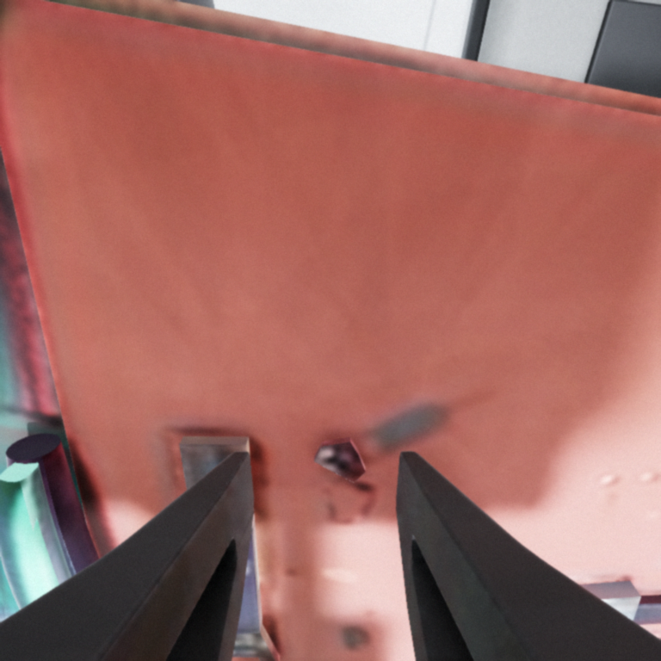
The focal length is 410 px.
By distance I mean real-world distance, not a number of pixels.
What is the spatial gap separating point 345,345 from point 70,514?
3.01 inches

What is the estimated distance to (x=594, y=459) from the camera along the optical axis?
0.300ft

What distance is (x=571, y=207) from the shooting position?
7.1 cm

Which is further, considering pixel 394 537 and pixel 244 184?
pixel 394 537

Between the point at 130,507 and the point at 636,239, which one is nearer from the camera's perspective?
the point at 636,239

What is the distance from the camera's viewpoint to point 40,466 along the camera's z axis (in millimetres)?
88

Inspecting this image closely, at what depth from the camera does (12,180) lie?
7.0 cm

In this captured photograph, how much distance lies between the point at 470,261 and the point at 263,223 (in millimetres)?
38

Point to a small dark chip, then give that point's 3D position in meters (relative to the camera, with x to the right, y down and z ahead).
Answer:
(333,452), at (0.001, 0.027, 0.089)

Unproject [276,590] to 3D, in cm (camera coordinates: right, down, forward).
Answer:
(-1.4, 7.0, 11.0)

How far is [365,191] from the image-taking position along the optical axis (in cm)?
7.0

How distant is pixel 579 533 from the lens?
0.100 meters

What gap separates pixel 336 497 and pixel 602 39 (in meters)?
0.713

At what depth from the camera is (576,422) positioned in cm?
8.8

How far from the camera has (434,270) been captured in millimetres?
75

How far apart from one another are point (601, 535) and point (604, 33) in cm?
68.9

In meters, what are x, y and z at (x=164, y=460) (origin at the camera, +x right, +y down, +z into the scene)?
(-0.038, 0.030, 0.093)

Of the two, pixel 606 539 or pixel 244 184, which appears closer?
pixel 244 184
